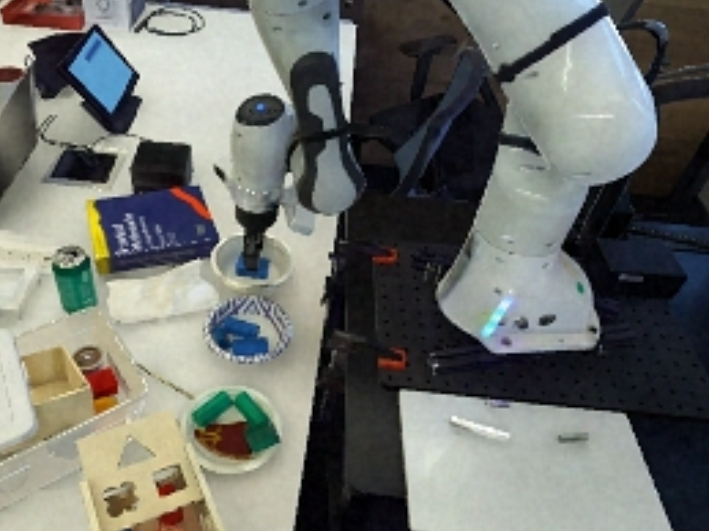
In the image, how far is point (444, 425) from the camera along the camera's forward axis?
0.810 metres

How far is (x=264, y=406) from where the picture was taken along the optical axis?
94.4cm

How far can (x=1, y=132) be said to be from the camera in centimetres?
127.3

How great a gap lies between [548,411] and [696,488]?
0.592ft

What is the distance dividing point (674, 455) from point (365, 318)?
1.396ft

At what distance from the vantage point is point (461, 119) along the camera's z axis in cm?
225.8

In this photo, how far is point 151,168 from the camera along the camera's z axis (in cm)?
125.8

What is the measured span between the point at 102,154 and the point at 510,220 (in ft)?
3.322

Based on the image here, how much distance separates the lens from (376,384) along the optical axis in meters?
0.849

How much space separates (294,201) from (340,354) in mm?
273

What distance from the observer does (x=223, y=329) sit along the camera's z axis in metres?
1.036

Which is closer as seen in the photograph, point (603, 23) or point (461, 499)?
point (603, 23)

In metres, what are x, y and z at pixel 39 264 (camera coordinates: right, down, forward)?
(-0.594, -0.001, 1.069)

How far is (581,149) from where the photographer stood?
61.8cm

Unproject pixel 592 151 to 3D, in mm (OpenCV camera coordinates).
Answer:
(213, -105, 616)

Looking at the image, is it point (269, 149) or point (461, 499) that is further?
point (269, 149)

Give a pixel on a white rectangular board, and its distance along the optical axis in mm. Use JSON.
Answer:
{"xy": [589, 472], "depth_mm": 799}
